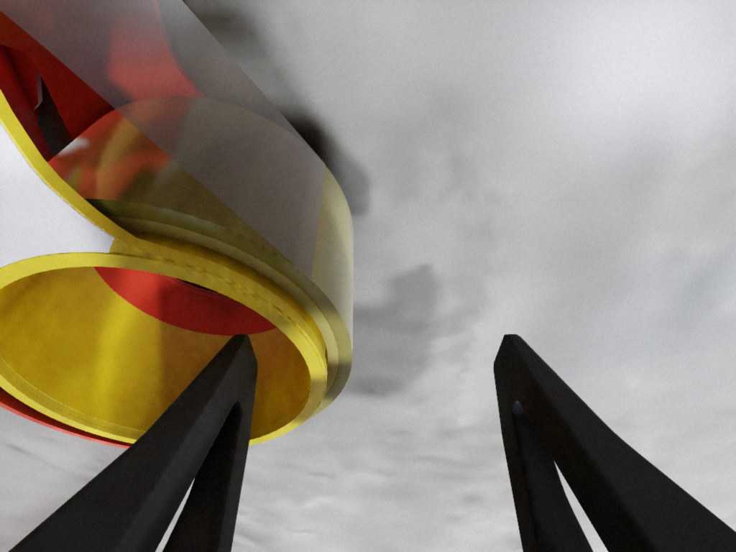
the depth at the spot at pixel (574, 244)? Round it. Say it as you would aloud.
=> Fifteen centimetres
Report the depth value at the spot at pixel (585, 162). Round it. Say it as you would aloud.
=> Twelve centimetres
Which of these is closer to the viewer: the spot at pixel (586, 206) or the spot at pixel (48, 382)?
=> The spot at pixel (48, 382)
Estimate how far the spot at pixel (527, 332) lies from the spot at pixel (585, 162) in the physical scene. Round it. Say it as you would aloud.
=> Eight centimetres
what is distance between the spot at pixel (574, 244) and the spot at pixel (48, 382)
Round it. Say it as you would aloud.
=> Seventeen centimetres
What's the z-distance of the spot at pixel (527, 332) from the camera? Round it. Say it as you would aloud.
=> Eighteen centimetres
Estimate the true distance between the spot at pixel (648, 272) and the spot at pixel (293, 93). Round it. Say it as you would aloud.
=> Fifteen centimetres
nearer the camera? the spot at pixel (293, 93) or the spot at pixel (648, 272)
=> The spot at pixel (293, 93)
